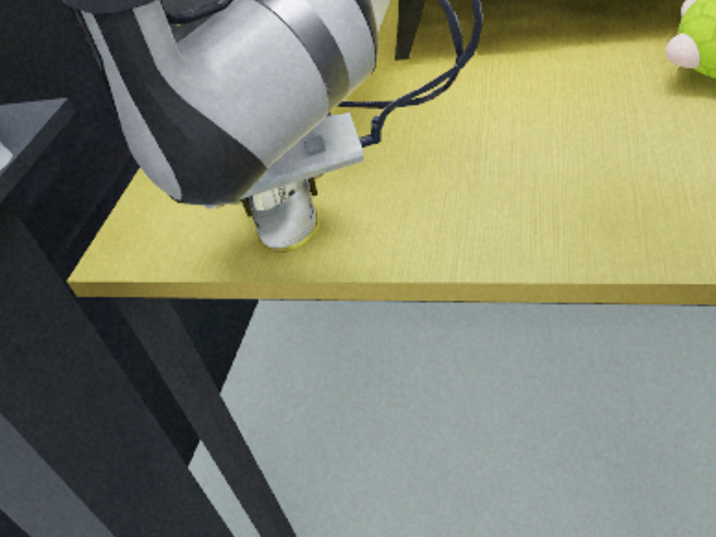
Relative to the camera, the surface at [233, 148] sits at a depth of 396 mm.
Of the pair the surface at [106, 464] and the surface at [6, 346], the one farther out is the surface at [106, 464].
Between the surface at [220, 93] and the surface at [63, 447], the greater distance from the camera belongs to the surface at [63, 447].
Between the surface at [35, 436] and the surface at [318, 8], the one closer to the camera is the surface at [318, 8].
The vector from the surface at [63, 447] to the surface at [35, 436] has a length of 35 mm.
